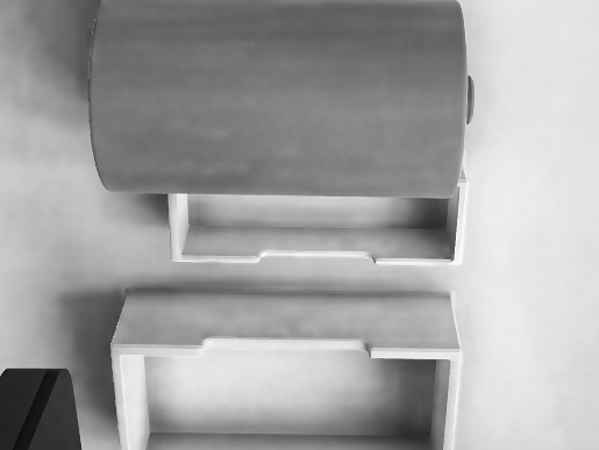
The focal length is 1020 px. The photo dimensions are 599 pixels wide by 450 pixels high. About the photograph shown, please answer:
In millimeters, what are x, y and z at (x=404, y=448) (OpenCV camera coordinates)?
(23, 48, 221)

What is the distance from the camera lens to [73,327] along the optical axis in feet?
0.70

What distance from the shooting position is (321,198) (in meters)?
0.20

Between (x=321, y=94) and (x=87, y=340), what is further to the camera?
(x=87, y=340)

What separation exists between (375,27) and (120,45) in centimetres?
3.9

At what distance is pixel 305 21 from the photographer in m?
0.16

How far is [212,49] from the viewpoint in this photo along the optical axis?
15.6 cm

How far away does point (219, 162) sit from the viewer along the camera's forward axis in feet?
0.52

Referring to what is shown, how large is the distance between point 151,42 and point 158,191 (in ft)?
0.08

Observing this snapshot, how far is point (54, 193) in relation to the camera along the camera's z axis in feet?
0.66

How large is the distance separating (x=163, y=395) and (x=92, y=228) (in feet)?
0.14

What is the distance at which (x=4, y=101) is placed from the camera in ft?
0.63

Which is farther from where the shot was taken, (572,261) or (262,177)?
(572,261)

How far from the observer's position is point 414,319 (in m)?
0.20

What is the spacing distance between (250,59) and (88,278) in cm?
7.3

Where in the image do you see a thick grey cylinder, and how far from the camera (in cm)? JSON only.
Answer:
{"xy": [396, 63], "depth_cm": 15.4}

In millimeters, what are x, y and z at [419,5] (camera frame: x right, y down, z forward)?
(19, -35, 161)

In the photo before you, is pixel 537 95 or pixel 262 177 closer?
pixel 262 177
